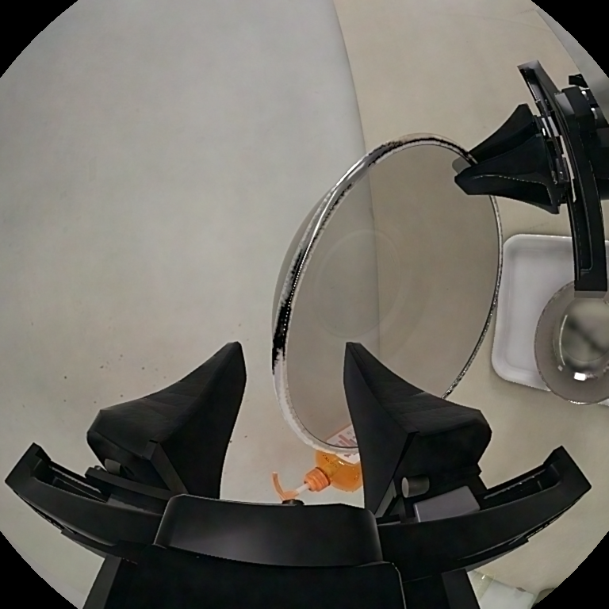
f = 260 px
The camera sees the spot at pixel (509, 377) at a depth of 27.1 cm.
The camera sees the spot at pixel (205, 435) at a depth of 6.4 cm.
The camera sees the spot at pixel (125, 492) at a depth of 3.5 cm.
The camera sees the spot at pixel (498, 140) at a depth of 10.4 cm.
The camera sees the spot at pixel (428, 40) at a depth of 22.2 cm.
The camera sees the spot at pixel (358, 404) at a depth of 8.3 cm.
